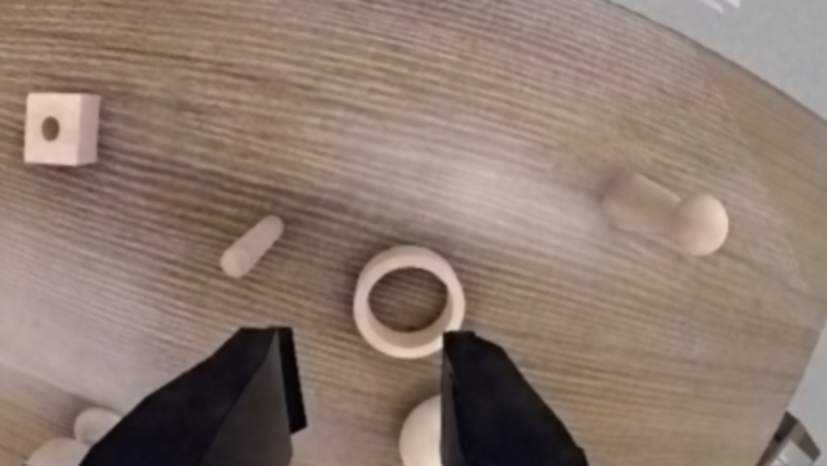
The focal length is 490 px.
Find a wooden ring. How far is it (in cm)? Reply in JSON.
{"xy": [417, 255], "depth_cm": 17.1}
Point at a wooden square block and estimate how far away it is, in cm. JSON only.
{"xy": [52, 128], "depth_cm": 16.1}
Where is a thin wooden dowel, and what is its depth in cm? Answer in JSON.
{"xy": [246, 259], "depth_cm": 13.3}
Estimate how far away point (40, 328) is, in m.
0.19
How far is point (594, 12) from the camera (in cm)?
16.7
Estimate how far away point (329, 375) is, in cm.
19.7
